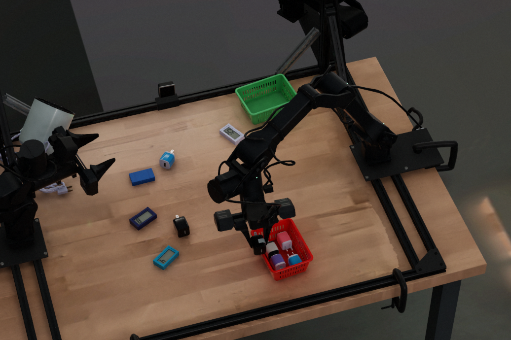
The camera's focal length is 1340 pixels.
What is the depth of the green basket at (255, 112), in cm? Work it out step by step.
True size ~ 14.3 cm
Edges: (243, 109), (287, 80)
Apparent size = sqrt((287 - 243)**2 + (109 - 80)**2) = 53 px
Depth = focal length * true size / apparent size = 1340 * 14.3 / 53 = 361.5 cm
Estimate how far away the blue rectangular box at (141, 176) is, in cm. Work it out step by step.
True size ~ 6.2 cm
Edges: (130, 180), (153, 174)
Apparent size = sqrt((153 - 130)**2 + (180 - 174)**2) = 24 px
Depth = focal length * true size / apparent size = 1340 * 6.2 / 24 = 346.2 cm
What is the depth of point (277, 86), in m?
3.604
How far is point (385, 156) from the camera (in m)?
3.410
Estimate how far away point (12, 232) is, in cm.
321.1
